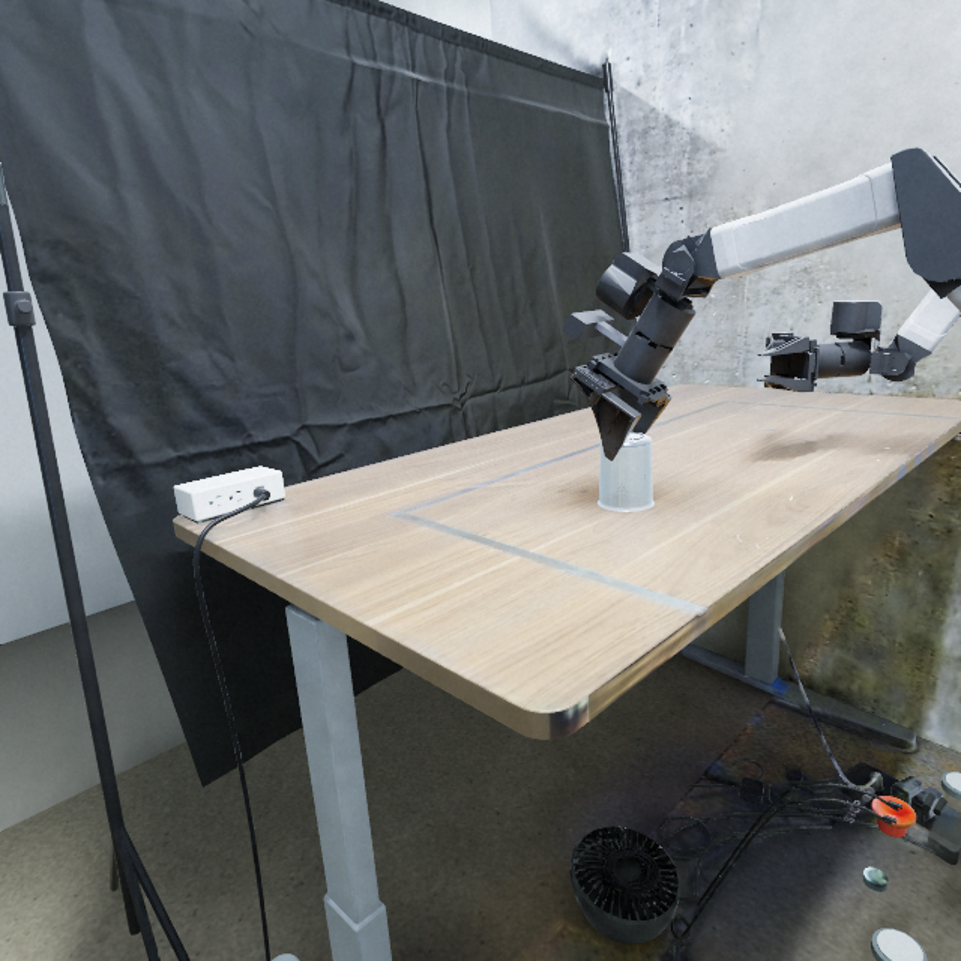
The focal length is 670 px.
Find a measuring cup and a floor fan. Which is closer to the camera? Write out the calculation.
Measuring cup: at (628, 472), depth: about 87.7 cm
Floor fan: at (602, 915), depth: about 120.5 cm
Depths: 87.7 < 120.5
Answer: measuring cup
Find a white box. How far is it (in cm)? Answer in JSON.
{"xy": [265, 484], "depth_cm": 101.0}
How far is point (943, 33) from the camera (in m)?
1.374
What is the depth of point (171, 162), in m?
1.029
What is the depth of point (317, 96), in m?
1.219
